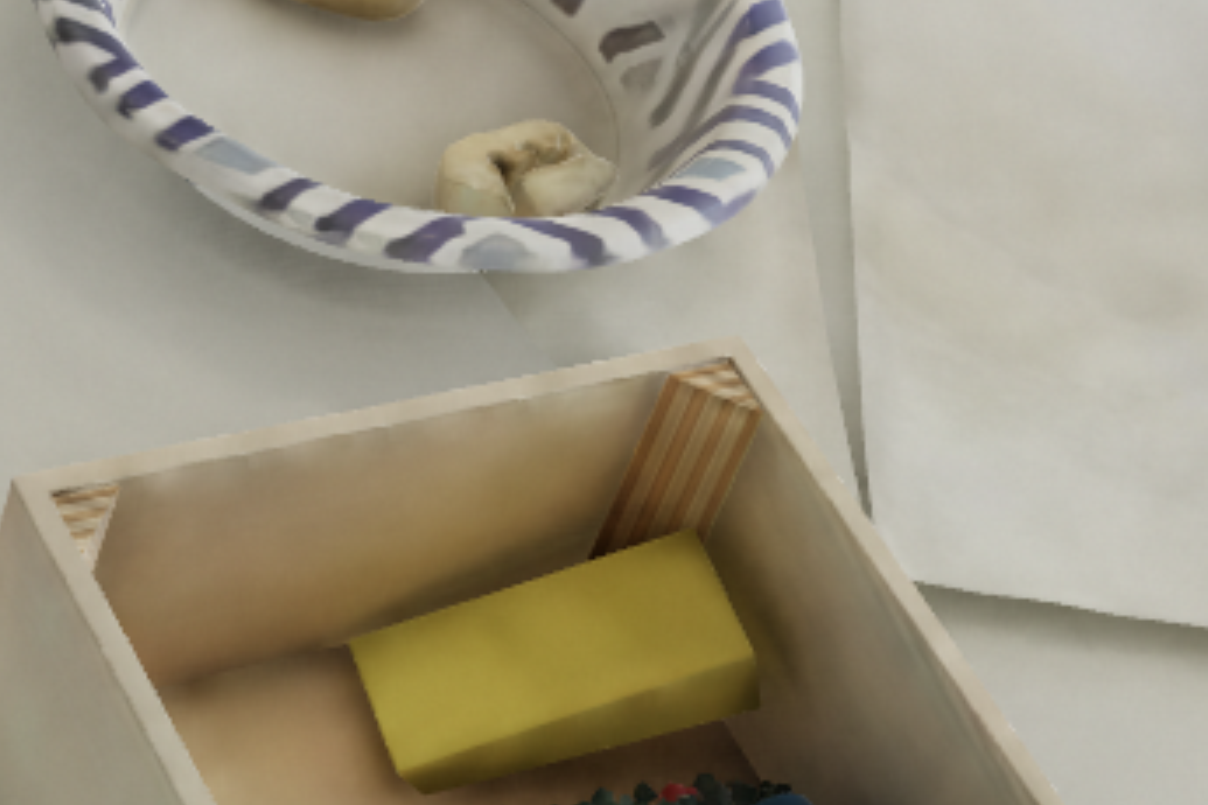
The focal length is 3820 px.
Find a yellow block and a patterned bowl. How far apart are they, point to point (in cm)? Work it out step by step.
Yellow block: at (463, 666), depth ≈ 62.2 cm
Patterned bowl: at (639, 22), depth ≈ 75.9 cm
Gap in the image plane ≈ 11.4 cm
Depth gap = 75.9 - 62.2 = 13.7 cm
Distance = √(gap in the image plane² + depth gap²) = √(11.4² + 13.7²) = 17.8 cm
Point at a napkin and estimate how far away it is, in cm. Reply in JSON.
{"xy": [1202, 376], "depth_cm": 74.9}
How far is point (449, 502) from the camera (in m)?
0.62
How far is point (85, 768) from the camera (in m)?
0.55
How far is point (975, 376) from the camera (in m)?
0.73
